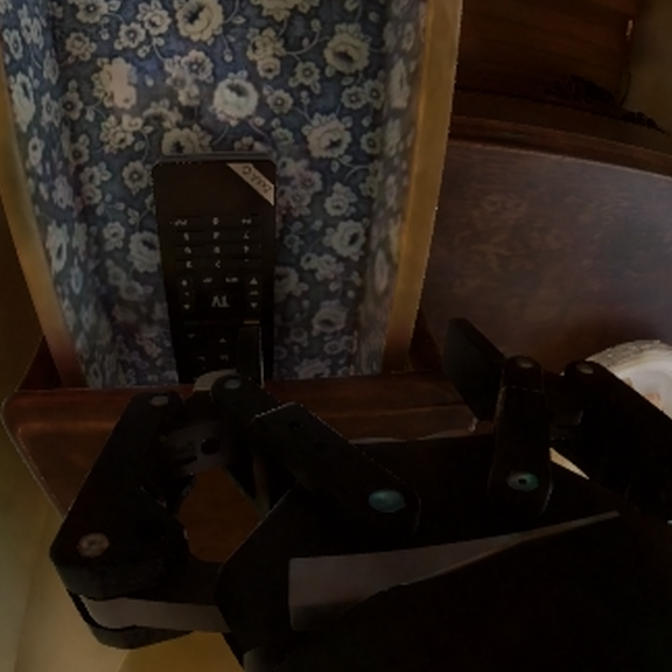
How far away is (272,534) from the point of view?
7.6 cm

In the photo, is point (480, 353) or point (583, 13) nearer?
point (480, 353)

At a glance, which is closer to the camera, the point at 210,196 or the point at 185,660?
the point at 210,196

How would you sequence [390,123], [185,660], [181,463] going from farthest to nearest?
1. [185,660]
2. [390,123]
3. [181,463]

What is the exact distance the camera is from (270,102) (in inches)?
7.85

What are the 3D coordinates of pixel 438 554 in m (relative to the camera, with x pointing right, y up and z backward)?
(0.016, -0.033, -0.067)

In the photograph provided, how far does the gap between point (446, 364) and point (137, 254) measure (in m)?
0.167

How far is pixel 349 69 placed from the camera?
0.640 ft

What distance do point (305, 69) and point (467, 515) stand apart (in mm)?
192

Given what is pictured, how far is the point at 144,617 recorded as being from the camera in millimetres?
69

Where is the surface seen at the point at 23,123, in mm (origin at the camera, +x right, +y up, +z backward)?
(-118, 84, -144)

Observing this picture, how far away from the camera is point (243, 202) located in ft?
0.661

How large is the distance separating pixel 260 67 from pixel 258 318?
0.123 meters

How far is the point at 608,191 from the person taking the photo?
293 mm

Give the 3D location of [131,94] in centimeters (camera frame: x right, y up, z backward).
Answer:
(-9.0, 11.1, -18.4)

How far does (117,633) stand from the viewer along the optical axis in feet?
0.227

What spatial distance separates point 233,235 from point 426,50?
0.379ft

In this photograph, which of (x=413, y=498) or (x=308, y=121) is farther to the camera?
(x=308, y=121)

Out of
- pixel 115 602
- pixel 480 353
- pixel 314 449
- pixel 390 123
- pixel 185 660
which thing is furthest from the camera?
pixel 185 660

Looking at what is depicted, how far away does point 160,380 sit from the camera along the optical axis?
293 mm

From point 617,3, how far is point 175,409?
1.430 metres

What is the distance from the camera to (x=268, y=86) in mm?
194

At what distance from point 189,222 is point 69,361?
0.091m
